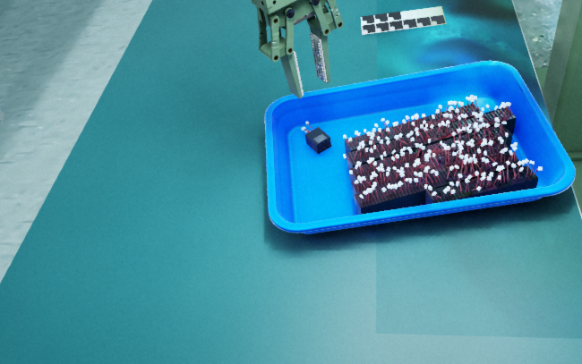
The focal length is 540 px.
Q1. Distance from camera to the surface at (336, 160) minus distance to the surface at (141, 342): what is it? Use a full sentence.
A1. From the camera, the surface at (336, 160) is more distant than the surface at (141, 342) by 147 millimetres.

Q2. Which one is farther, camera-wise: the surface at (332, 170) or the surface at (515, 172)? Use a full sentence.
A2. Between the surface at (332, 170) and the surface at (515, 172), the greater distance from the camera belongs to the surface at (332, 170).

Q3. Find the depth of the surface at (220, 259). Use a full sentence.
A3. Along the camera's viewing axis, the surface at (220, 259) is 694 millimetres out.

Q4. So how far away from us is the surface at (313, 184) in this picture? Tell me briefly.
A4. The depth at the surface at (313, 184) is 754 millimetres.

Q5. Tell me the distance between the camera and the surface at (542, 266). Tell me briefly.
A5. The depth at the surface at (542, 266) is 613 millimetres.

